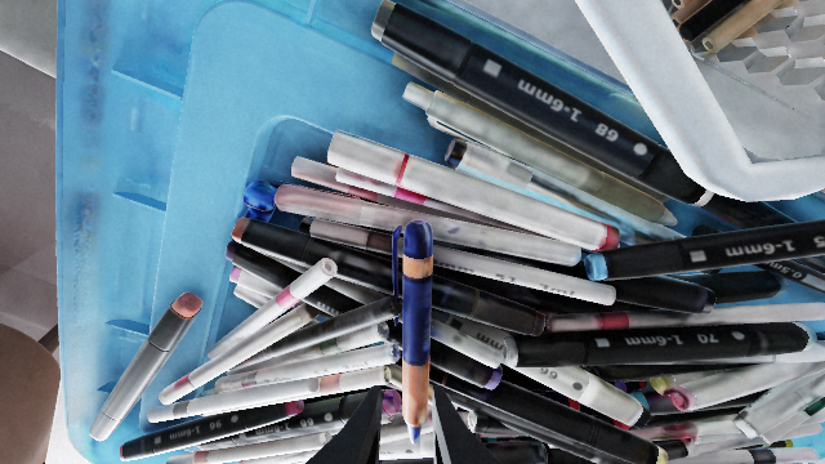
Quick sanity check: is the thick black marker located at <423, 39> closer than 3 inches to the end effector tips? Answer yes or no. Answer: No
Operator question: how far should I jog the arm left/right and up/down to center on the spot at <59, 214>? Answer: Left by 6.0 inches, then up by 2.3 inches
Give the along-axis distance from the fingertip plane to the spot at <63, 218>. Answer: 1.9 inches
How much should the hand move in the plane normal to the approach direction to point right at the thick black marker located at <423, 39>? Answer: Right by 0.2 inches, then up by 5.0 inches
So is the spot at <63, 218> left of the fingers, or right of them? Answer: Left
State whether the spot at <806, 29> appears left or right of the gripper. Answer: Right
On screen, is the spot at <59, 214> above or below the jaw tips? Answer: Above
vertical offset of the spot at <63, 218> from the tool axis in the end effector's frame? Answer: Up by 2.2 inches
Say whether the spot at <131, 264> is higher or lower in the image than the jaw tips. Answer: Higher
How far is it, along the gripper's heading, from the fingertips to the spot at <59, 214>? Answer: 1.8 inches
